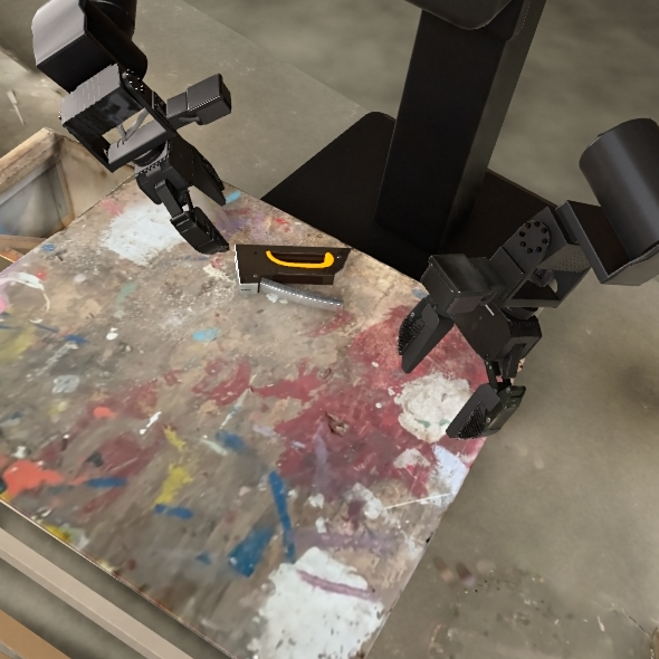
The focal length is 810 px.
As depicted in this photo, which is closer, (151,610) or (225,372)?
(225,372)

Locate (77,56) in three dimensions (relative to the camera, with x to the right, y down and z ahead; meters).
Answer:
(-0.282, -0.306, 0.914)

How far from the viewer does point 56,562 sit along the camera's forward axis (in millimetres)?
1397

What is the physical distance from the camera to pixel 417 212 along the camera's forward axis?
1.526 meters

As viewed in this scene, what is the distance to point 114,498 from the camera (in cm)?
93.2

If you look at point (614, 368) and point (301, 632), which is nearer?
point (301, 632)

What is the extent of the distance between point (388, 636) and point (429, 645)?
7.0 cm

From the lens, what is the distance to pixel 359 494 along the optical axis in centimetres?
97.3

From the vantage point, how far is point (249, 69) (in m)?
2.339

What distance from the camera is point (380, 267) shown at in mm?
1211

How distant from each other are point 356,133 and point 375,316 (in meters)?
0.757

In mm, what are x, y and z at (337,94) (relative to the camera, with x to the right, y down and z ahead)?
(24, -673, 2307)

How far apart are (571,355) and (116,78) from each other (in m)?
1.212

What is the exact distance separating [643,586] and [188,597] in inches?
37.09

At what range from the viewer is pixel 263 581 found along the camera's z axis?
0.894 meters

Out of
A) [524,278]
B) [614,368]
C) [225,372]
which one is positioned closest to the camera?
[524,278]

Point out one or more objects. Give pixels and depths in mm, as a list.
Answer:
- staple gun (275, 265): 1155 mm

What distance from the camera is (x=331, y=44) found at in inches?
97.25
